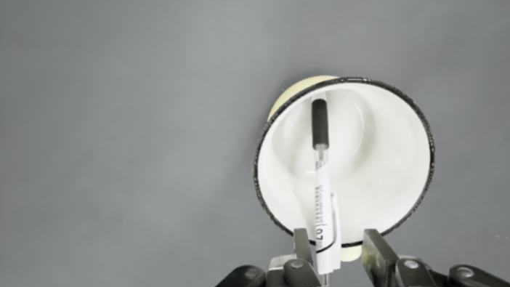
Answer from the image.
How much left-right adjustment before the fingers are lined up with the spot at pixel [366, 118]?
Close to 0.036 meters to the right.
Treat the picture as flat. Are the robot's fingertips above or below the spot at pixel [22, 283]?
The robot's fingertips appear above the spot at pixel [22, 283] in the picture.
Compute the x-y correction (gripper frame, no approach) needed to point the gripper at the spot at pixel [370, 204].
The offset is 0.028 meters to the right and 0.014 meters up.
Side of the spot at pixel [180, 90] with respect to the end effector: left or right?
Left, judging by the image.
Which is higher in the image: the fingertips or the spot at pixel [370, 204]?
The spot at pixel [370, 204] is higher in the image.
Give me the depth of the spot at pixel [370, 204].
The depth is 0.194 meters.
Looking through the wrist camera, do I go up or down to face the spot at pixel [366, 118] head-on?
Head up to aim at the spot at pixel [366, 118].
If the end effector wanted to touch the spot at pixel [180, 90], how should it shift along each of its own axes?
The fingertips will meet the spot at pixel [180, 90] after a gripper-frame move of 0.105 meters to the left, 0.087 meters up and 0.078 meters forward.
